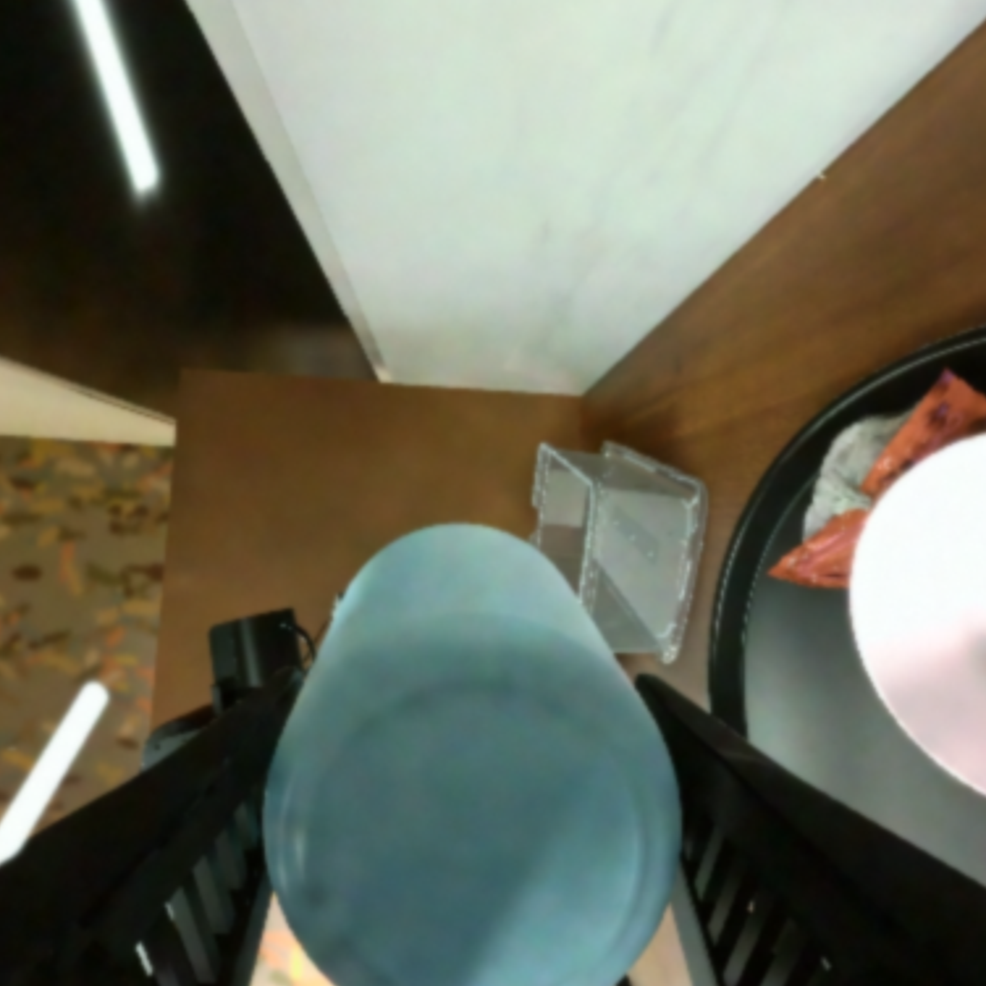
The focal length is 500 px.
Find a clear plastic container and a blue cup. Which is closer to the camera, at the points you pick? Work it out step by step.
Clear plastic container: at (698, 494), depth ≈ 44.9 cm
Blue cup: at (436, 735), depth ≈ 6.4 cm
Depths: 6.4 < 44.9
Closer: blue cup
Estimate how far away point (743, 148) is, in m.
0.318
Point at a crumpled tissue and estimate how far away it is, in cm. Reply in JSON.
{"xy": [871, 441], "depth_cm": 24.6}
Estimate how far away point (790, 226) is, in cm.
36.2
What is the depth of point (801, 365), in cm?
34.1
